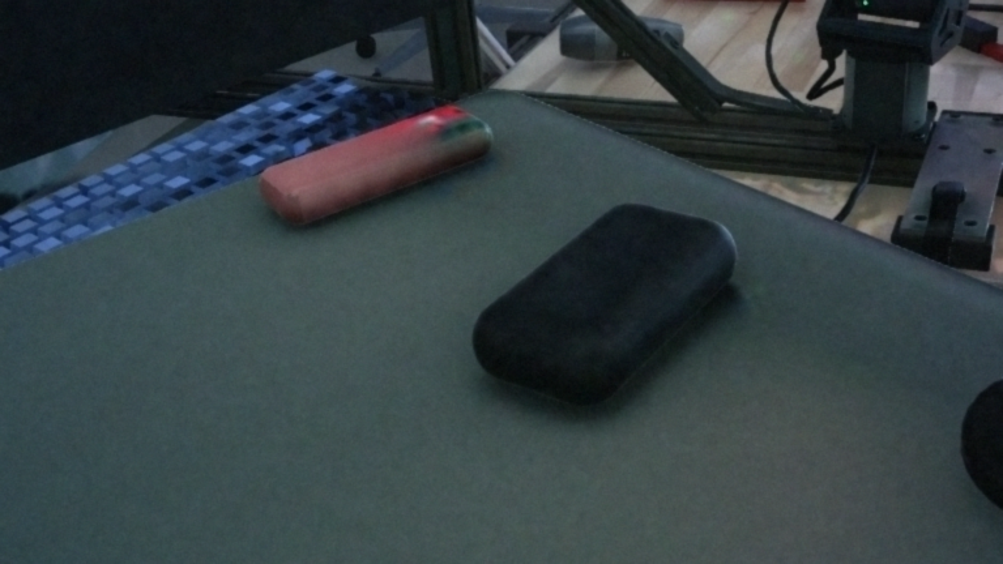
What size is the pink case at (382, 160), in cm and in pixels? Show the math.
Physical size ≈ 11.9 cm
Endpoints: (266, 203), (485, 123)
Apparent size = √((485 − 266)² + (203 − 123)²) = 233 px
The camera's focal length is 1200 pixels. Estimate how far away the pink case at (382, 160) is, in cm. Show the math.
Distance from the camera = focal length × physical size / apparent size = 1200 × 11.9 / 233 = 61.3 cm
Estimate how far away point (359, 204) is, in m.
0.596
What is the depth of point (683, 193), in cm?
56.7
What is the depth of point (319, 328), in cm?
50.0
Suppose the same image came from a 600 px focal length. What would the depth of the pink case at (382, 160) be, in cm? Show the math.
Distance from the camera = focal length × physical size / apparent size = 600 × 11.9 / 233 = 30.6 cm
